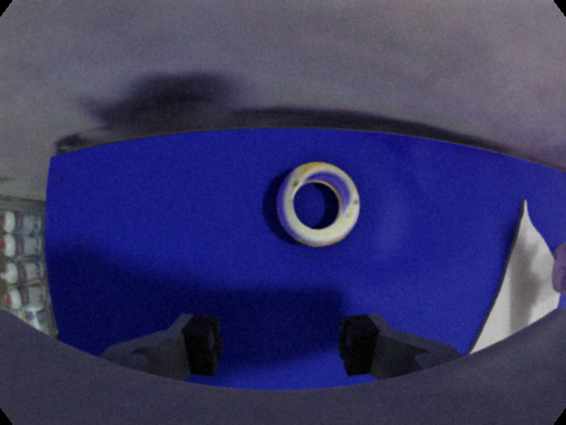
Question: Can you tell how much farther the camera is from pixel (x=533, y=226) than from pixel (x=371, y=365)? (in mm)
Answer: 58 mm

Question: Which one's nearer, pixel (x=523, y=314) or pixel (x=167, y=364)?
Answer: pixel (x=167, y=364)

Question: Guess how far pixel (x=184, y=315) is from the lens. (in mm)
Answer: 77 mm

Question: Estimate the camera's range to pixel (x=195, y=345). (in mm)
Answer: 65 mm

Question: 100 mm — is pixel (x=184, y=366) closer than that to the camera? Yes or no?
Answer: yes

